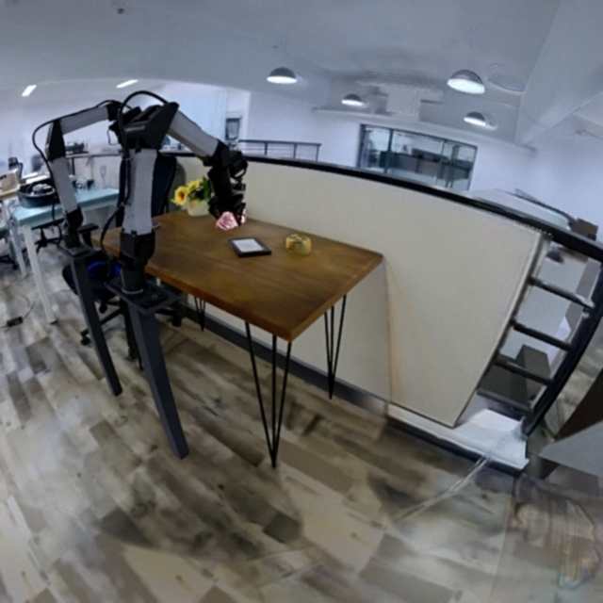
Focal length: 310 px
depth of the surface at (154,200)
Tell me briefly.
Roughly 154.6 cm.
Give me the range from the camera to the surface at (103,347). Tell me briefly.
The camera is 114.5 cm from the surface at (103,347).
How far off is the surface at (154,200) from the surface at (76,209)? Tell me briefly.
Around 73.9 cm, point to point.
